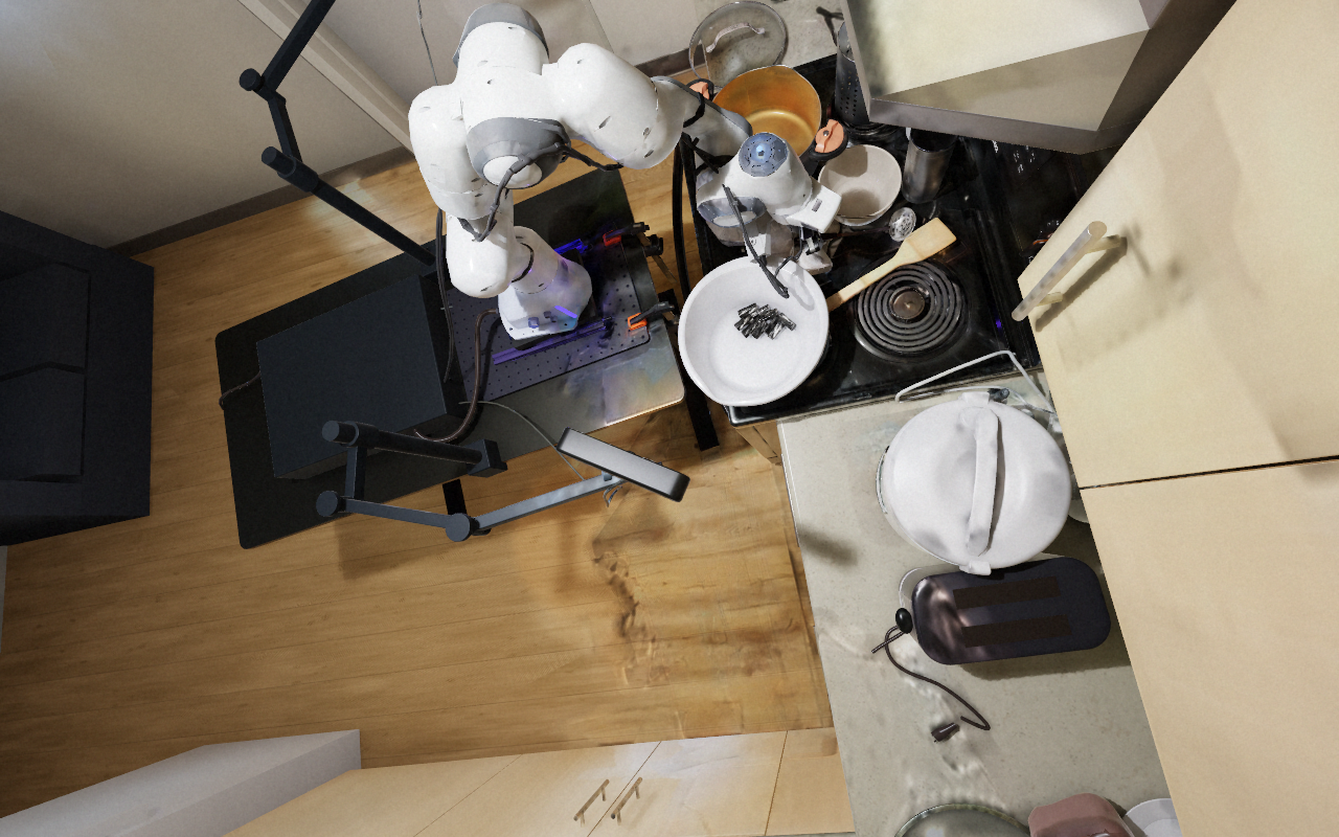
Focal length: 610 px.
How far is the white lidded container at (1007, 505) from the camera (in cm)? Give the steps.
Actual size ≈ 26.0 cm
Opposite edges: (935, 557), (1017, 409)
Size in the image = √((1017 − 935)² + (557 − 409)²) = 169 px
Distance from the camera = focal length × actual size / size in the image = 610 × 26.0 / 169 = 93.8 cm
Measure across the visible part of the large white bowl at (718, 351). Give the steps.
Actual size ≈ 27.6 cm
Opposite edges: (677, 331), (828, 331)
Size in the image = 828 − 677 = 151 px
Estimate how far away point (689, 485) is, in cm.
216.4
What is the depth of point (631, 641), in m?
2.127
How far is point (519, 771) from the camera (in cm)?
189.1
